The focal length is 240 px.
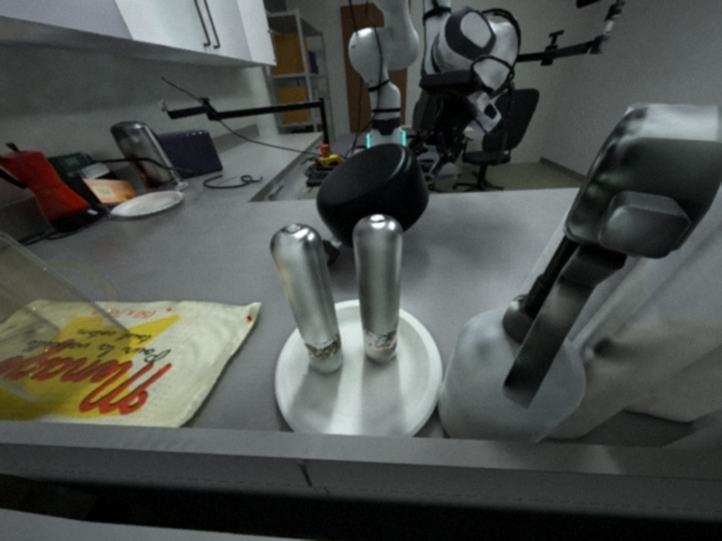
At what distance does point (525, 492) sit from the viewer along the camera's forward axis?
0.683ft

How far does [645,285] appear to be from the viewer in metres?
0.14

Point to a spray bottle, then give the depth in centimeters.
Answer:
(642,161), 6.6 centimeters

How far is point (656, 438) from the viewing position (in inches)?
10.10

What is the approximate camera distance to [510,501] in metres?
0.23

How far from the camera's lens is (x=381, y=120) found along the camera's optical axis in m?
0.89

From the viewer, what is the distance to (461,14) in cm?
47.0

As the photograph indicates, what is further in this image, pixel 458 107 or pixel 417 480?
pixel 458 107

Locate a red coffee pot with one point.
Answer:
(22,166)

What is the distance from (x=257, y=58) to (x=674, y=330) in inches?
89.68

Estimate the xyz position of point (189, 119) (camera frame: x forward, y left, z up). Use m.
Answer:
(1.437, 1.048, 0.921)

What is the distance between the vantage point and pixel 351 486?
234 mm

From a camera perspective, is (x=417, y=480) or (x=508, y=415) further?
(x=417, y=480)

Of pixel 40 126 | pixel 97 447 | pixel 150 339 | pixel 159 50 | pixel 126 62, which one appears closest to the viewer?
pixel 97 447

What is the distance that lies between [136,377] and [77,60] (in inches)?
53.05

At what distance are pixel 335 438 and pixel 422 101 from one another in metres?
1.85

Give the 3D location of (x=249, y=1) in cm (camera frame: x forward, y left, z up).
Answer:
(152.7, 72.3, 174.9)

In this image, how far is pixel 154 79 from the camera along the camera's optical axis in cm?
121.6

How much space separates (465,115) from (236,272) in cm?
63.0
